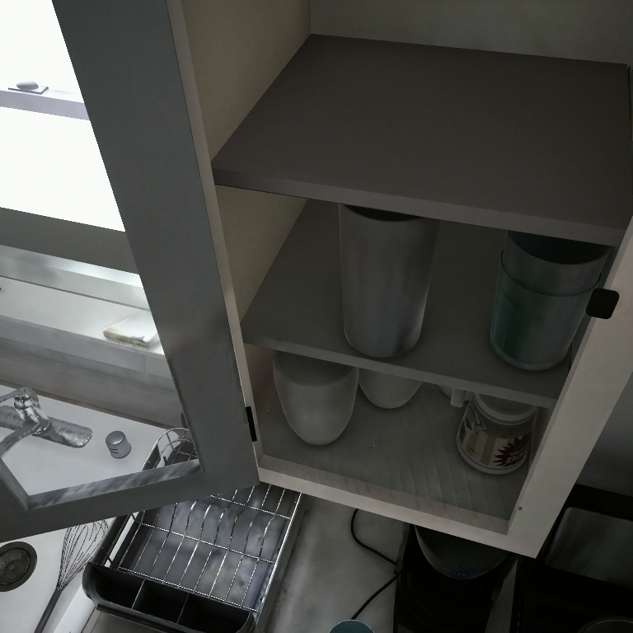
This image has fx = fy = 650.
Of the cutlery caddy at column 165, row 604 and the sink drain strainer at column 11, row 569, the camera is farther from the sink drain strainer.
Relative to the camera, point column 593, row 559 sits at a depth of 107.1 centimeters.
Of point column 357, row 272 and point column 506, row 424, the one with the larger depth is point column 506, row 424.
The vector from the cutlery caddy at column 165, row 604 to point column 452, row 226 has a length of 83.1 centimeters.
The z-distance from the camera to point column 132, row 107 is 41.9 centimeters.
The distance from the camera to the whisk at column 46, row 615 is 134.4 centimeters.
The estimated distance from the sink drain strainer at column 11, row 569 to the whisk at column 46, row 615 is 18.0 centimeters.
Between point column 357, row 576 and point column 177, row 103, the one lying at greater depth is point column 357, row 576.
